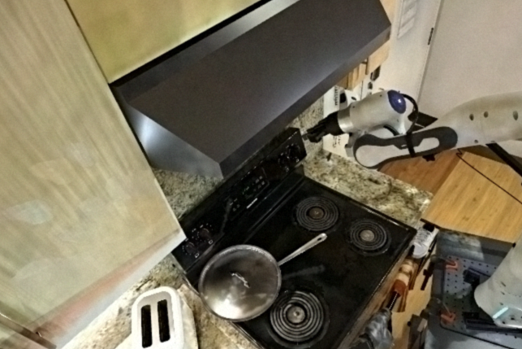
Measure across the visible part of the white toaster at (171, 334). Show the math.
Physical span ≈ 22.5 cm
Endpoints: (131, 340), (195, 332)
Span in the image = √((195 − 131)² + (340 − 332)²) = 64 px
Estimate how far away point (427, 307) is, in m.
1.17
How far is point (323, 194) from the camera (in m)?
1.56
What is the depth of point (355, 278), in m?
1.26
